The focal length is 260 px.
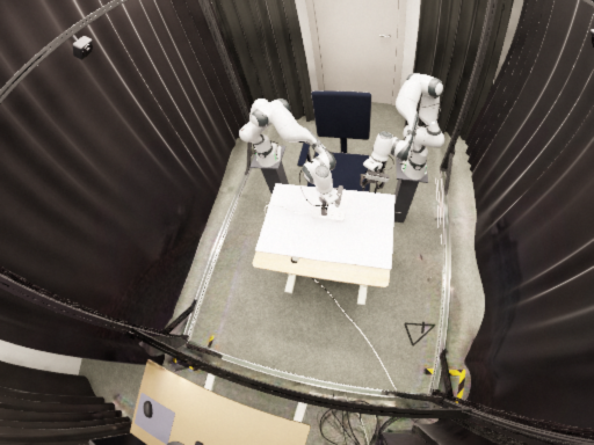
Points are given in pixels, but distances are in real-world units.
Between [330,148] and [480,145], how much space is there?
1.659 m

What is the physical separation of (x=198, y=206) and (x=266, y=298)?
3.531 feet

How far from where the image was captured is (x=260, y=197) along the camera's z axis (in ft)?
8.483

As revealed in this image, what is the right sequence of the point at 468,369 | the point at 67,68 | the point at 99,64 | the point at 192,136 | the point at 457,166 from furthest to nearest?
the point at 457,166
the point at 192,136
the point at 468,369
the point at 99,64
the point at 67,68

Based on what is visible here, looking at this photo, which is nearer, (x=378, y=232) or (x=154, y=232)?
(x=378, y=232)

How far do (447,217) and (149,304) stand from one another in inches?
105.30

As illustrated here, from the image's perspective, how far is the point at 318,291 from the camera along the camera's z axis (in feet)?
6.670

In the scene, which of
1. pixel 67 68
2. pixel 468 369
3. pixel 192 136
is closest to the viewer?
pixel 67 68

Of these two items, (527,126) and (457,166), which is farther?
(457,166)

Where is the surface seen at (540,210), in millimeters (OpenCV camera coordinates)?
(1477, -74, 1073)

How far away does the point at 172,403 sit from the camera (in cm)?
107.7

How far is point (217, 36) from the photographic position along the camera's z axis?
5.375ft

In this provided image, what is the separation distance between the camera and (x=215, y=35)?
162.9cm

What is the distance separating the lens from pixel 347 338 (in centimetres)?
180.9

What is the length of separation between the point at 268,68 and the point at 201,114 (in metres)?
0.931

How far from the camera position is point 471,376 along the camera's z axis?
55.60 inches

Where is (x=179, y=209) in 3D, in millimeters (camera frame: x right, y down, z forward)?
(-1019, -115, 2073)

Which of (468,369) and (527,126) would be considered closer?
(527,126)

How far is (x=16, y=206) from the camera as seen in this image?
0.722m

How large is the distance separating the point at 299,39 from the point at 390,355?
9.489 feet

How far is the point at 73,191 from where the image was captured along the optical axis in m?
1.047

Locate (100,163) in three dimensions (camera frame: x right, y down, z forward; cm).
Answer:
(-121.2, -36.1, 124.0)

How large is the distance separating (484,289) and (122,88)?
10.114ft
